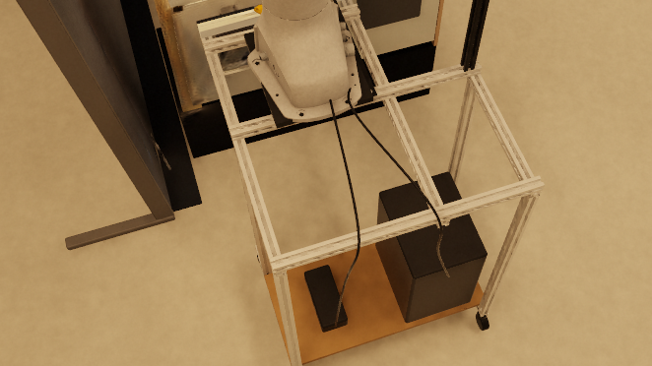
### More than 4m between the camera and the spot at (362,304)? Yes or no?
no

### More than 0.9m between the camera and the spot at (385,33)? Yes or no?
yes

### More than 3m between the camera and the spot at (168,236)? Yes or no?
no

### More than 2.9m between the camera and the spot at (38,45)? Yes or no?
no

